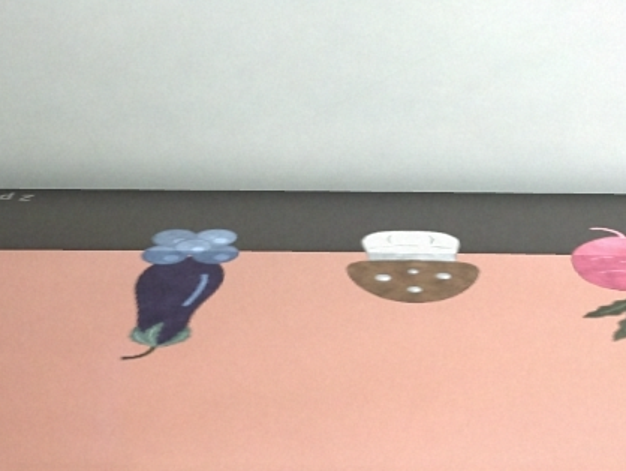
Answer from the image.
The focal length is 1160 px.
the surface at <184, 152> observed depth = 11.5 in
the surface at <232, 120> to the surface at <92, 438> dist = 4.5 in
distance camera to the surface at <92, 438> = 7.6 in
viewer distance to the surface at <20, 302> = 9.3 in
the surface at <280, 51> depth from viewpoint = 11.0 in
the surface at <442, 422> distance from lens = 7.7 in
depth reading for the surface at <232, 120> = 11.3 in
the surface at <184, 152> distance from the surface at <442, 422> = 4.8 in
